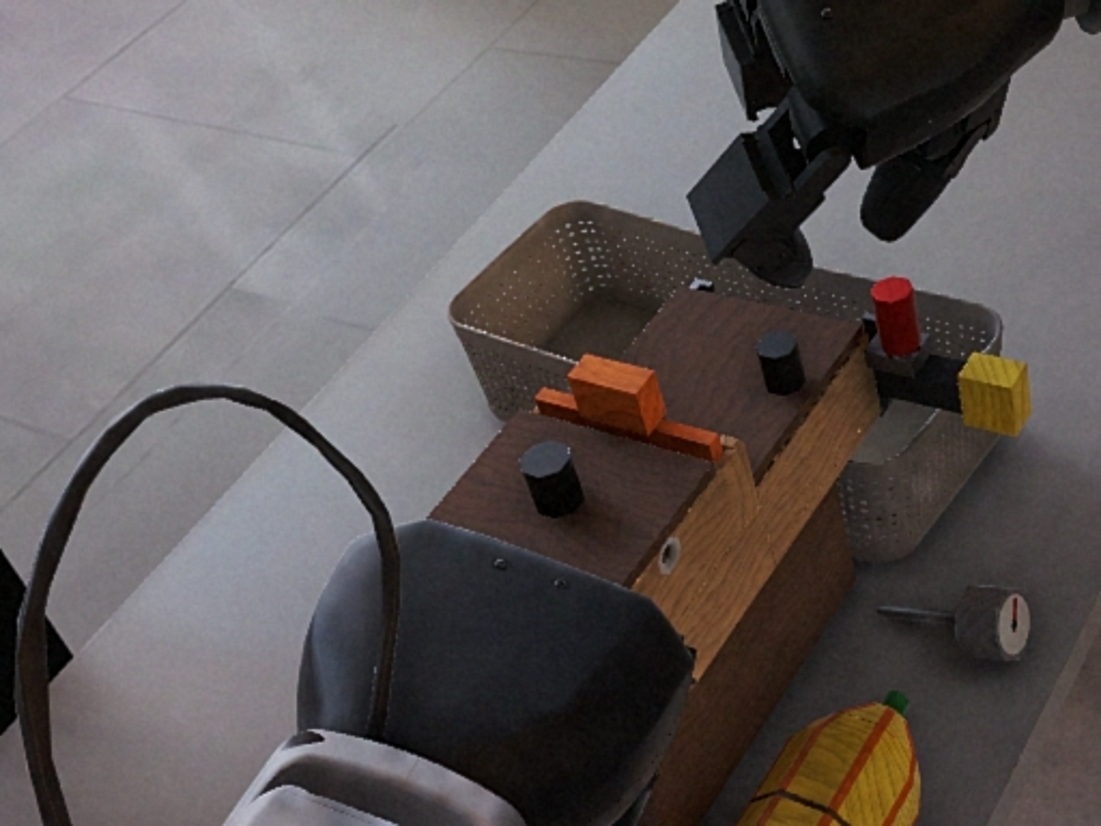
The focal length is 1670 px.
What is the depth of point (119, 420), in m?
0.286
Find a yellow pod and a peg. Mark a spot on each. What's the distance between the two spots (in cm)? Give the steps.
Yellow pod: pixel (831, 753), depth ~ 55.2 cm
Peg: pixel (889, 310), depth ~ 59.0 cm
Gap in the image plane ~ 15.1 cm
Depth gap = 59.0 - 55.2 = 3.8 cm
Total distance = sqrt(gap in the image plane**2 + depth gap**2) = sqrt(15.1**2 + 3.8**2) = 15.6 cm
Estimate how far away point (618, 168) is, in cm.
92.8
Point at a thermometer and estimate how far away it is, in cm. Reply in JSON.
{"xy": [977, 624], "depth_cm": 60.3}
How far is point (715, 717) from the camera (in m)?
0.588
